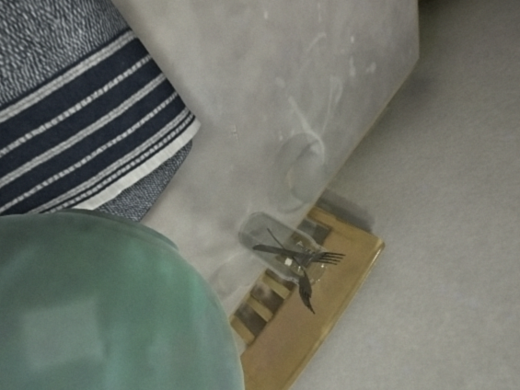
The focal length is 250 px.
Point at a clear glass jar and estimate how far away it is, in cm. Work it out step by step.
Position in the image: (275, 246)
Edges: (245, 219), (322, 276)
Apparent size = √((322 - 245)² + (276 - 219)²) = 96 px
Actual size ≈ 15.0 cm
Depth = focal length × actual size / apparent size = 250 × 15.0 / 96 = 39.1 cm
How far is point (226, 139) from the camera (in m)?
0.358
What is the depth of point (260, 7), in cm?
31.6
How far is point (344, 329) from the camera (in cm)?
55.2
